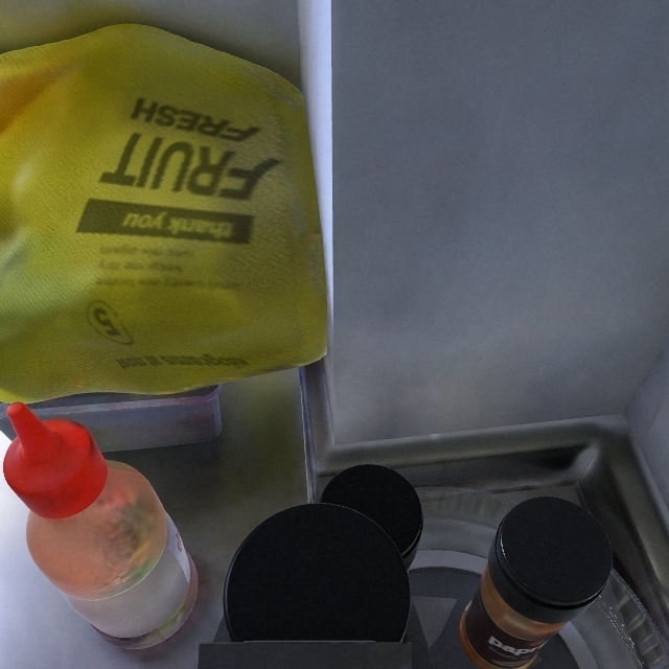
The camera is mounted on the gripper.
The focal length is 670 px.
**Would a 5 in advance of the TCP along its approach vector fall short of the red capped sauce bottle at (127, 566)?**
No

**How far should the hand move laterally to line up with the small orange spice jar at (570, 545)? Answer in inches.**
3.5 in to the right

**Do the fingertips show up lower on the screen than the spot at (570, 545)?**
Yes

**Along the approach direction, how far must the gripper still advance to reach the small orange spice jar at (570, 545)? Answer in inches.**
1.7 in

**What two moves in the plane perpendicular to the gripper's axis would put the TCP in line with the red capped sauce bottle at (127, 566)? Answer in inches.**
3.1 in to the left and 0.7 in down

